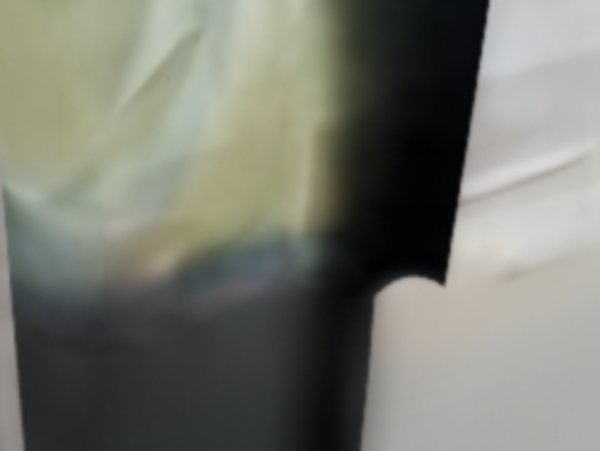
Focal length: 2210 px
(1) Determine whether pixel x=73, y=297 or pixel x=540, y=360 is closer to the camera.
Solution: Pixel x=73, y=297
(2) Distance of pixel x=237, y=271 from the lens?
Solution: 1.99 metres
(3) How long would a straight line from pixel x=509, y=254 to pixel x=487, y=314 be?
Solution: 0.08 metres
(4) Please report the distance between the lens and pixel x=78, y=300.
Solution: 1.93 metres
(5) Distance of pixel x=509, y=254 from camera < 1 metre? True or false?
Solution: False
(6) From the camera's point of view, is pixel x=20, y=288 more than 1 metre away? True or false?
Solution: True
